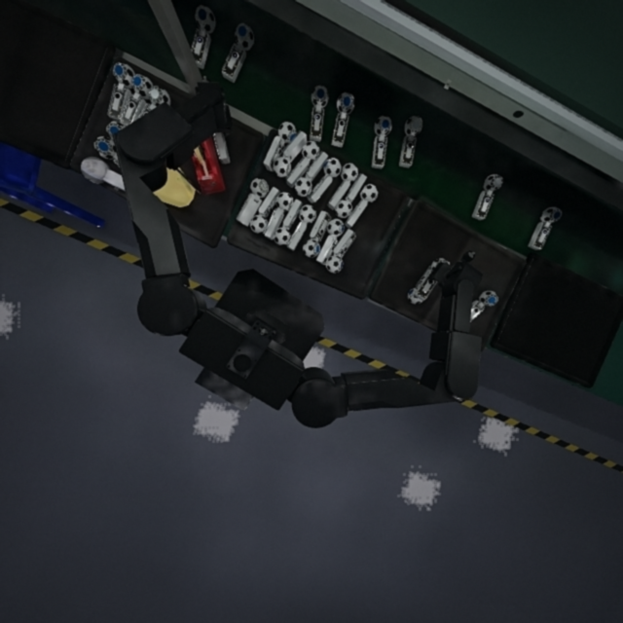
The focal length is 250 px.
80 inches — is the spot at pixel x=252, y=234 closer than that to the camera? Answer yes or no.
yes
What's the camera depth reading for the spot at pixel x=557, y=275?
The depth is 42.9 inches.
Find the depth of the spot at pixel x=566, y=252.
About 43.2 inches.
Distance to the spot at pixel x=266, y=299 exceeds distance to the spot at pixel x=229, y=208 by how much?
The spot at pixel x=266, y=299 is farther by 21.1 inches.
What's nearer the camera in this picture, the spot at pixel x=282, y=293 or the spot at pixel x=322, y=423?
That's the spot at pixel x=322, y=423.
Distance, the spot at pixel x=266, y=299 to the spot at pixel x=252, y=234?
Approximately 22.1 inches.
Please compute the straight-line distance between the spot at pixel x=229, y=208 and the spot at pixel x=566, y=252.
56.4 inches or so.
